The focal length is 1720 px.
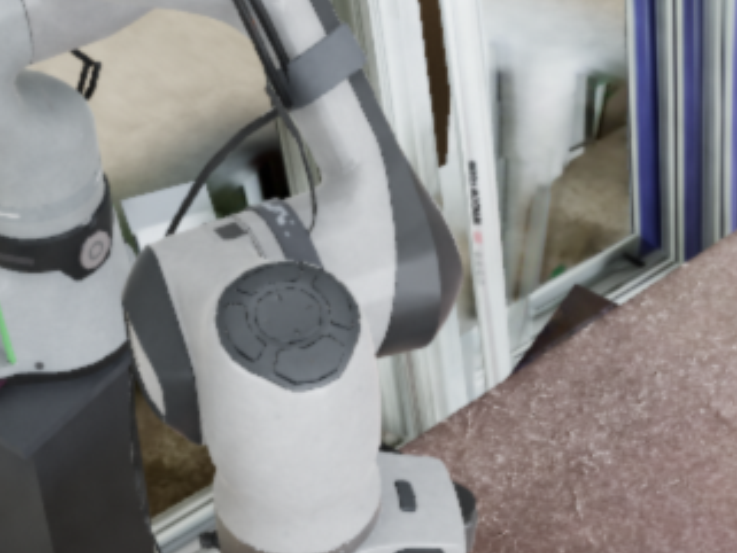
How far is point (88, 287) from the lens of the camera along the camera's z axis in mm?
1409

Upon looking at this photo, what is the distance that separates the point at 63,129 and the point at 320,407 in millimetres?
581

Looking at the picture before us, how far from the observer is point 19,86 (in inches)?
51.53

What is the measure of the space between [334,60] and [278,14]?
3.7 centimetres

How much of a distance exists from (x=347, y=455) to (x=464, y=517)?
150 mm

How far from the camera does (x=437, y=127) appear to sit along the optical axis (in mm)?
2820

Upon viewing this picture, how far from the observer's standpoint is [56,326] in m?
1.42

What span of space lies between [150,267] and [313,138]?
0.392ft

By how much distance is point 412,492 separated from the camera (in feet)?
2.99

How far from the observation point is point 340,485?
2.730 feet

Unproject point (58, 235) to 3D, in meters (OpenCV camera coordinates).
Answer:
(-0.246, -0.033, 1.356)

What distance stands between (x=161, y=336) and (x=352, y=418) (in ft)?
0.37

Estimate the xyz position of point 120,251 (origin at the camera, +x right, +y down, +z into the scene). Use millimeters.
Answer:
(-212, -22, 1461)

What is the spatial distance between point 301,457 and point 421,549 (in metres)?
0.12

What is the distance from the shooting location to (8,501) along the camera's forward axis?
160.5 cm

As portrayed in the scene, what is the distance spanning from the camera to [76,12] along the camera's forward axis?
1.23m

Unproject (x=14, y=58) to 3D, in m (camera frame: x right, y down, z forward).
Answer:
(-0.253, -0.156, 1.229)

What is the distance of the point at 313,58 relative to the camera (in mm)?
897
